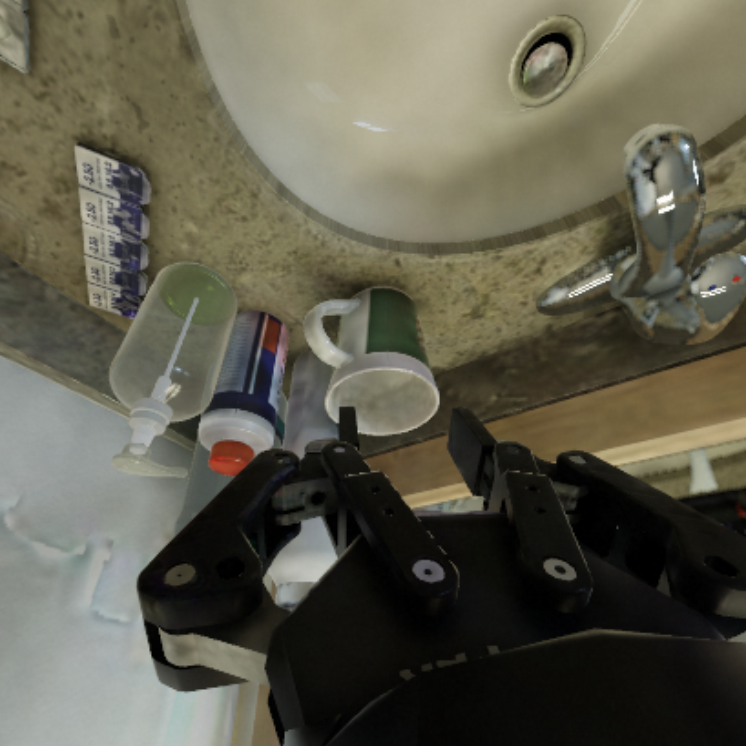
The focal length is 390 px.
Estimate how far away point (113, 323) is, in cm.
39.4
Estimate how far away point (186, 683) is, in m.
0.08
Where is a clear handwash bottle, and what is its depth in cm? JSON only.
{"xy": [181, 345], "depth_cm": 27.8}
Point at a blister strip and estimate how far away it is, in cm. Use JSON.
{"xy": [115, 270], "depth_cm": 32.7}
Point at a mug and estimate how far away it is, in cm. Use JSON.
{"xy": [383, 398], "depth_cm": 36.2}
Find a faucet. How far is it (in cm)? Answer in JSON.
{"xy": [679, 194], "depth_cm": 20.7}
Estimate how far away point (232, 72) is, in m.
0.27
